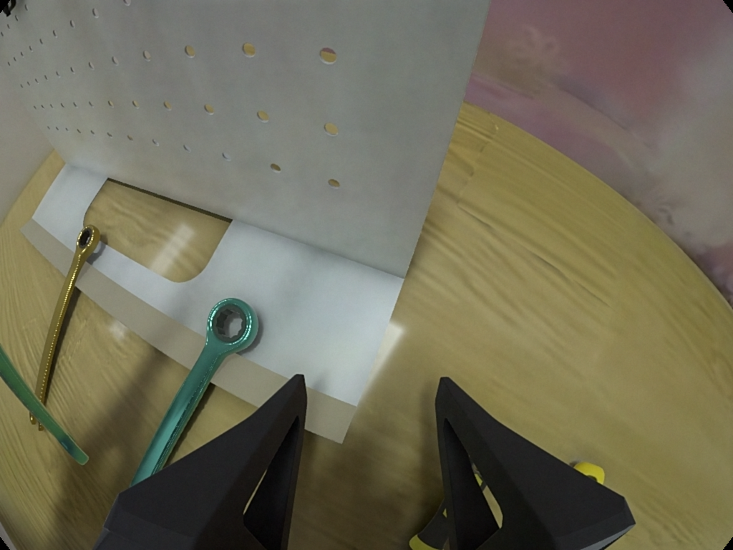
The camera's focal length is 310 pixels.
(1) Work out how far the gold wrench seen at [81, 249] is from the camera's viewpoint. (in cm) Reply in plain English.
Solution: Roughly 14.9 cm.
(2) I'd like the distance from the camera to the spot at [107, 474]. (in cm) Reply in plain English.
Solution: It's 11.3 cm away.
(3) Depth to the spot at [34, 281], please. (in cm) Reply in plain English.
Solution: The depth is 15.5 cm.
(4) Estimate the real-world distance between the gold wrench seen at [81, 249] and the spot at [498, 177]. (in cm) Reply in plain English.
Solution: approx 28.9 cm
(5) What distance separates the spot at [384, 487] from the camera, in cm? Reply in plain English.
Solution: Somewhere near 12.3 cm.
